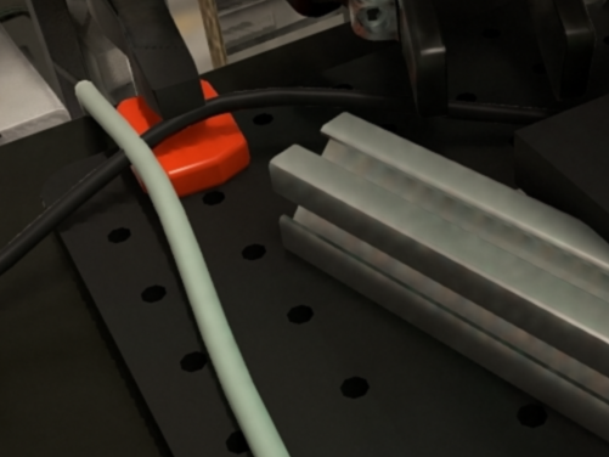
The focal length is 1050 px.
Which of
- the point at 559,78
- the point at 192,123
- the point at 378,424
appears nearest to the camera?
the point at 378,424

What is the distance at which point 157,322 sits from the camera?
0.236 metres

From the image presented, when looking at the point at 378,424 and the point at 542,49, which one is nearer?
the point at 378,424

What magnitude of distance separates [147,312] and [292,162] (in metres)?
0.047

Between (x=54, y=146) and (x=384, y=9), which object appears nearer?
(x=384, y=9)

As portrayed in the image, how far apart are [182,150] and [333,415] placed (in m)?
0.093

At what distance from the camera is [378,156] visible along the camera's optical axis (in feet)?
0.756

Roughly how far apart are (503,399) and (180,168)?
105 millimetres

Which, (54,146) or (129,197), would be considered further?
(54,146)

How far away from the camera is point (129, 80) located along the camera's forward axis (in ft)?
5.366

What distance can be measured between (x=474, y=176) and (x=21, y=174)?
0.493 ft

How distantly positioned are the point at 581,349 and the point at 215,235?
0.103 meters

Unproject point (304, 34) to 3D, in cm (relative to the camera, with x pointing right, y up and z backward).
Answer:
(0.0, 21.2, -115.3)

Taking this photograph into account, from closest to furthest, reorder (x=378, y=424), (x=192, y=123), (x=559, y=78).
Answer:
(x=378, y=424) → (x=559, y=78) → (x=192, y=123)

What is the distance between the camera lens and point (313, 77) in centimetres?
30.9

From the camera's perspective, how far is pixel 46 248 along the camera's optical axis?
28.3cm

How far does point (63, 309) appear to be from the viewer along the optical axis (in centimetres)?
26.3

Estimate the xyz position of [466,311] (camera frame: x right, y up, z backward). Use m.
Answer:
(0.033, -0.017, -0.215)

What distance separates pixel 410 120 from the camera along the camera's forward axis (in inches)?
11.20

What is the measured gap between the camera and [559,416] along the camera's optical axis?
0.201m

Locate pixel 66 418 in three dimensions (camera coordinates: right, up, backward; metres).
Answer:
(-0.052, -0.042, -0.235)

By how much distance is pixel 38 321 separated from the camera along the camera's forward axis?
0.261 m

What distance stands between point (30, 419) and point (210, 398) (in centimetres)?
4.6
